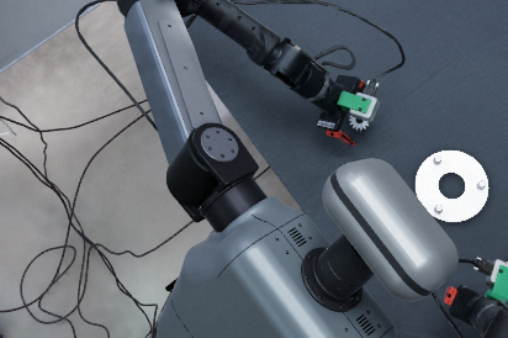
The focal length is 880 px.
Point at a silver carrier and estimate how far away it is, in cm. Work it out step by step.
Location: (462, 209)
Endpoints: (415, 186), (488, 186)
Size in the image = 488 - 415 = 73 px
Real size ≈ 13.6 cm
Depth = focal length · real size / size in the image = 880 · 13.6 / 73 = 163.9 cm
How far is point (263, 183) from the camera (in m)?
2.633
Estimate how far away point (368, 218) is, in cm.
104.2
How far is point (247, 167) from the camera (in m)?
1.268
